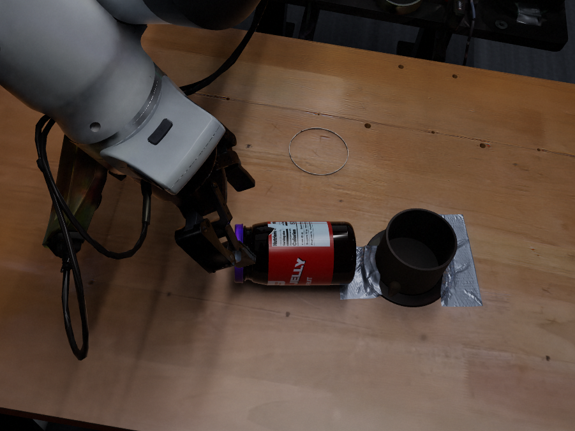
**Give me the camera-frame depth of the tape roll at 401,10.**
roughly 99.6 centimeters

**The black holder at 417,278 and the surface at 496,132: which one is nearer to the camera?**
the black holder at 417,278

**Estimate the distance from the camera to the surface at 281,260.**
roughly 65.9 centimeters

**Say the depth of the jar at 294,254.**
roughly 66.0 centimeters

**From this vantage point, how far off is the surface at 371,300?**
roughly 71.1 centimeters

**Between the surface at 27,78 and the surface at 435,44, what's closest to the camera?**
the surface at 27,78

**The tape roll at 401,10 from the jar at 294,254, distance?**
roughly 53.0 centimeters

